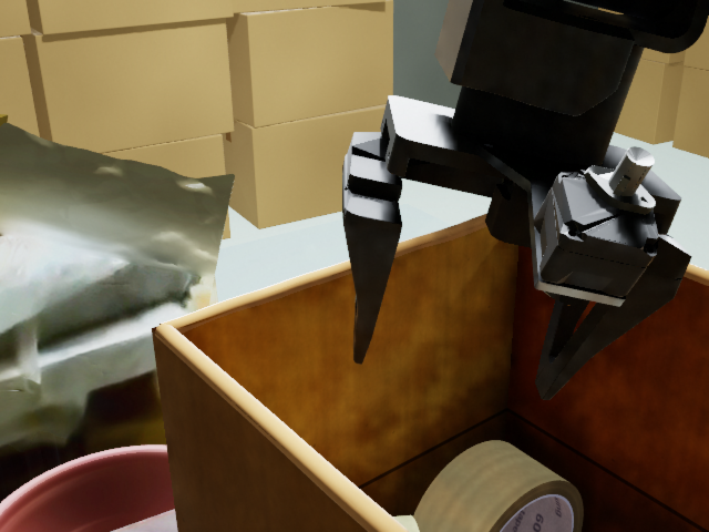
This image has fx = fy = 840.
### quick check: the point at <564, 443> or the point at <184, 428> closer to cam?
the point at <184, 428>

### How far off is the point at <694, 467> from whoever took this picture (inches)?
~16.7 inches

### Which would the camera see as farther away: the point at <493, 248> or the point at <180, 467>?
the point at <493, 248>

### Need depth of the point at <345, 318> from the camera. Give it in inches.
~16.3 inches

### Depth to the point at <183, 435>, please. Give it in inches.
~14.0 inches

### Find the real distance, not the image one, between the point at <180, 467> and the point at <184, 428>. Give it in inches.
~1.1 inches

### What distance is there between the point at <694, 467> and the point at <345, 318> (inches)?
~7.5 inches

